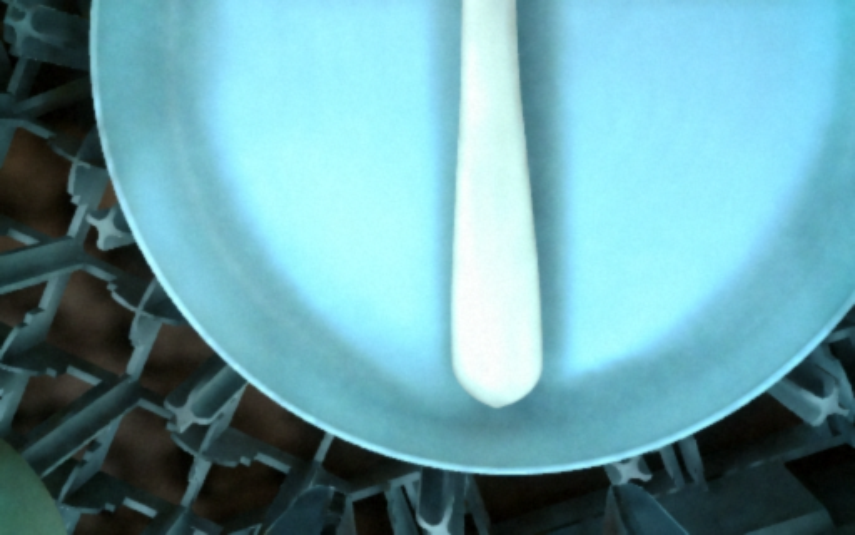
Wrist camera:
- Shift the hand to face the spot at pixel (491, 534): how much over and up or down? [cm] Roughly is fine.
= 1 to the right; 16 down
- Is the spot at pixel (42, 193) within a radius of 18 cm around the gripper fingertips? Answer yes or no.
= No
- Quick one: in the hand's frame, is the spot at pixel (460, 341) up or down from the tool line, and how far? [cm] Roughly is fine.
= 4 down
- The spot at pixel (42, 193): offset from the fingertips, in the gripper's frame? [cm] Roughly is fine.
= 15 to the left; 5 down; 21 forward
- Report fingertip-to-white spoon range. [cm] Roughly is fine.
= 11
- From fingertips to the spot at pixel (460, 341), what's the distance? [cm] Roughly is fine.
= 11
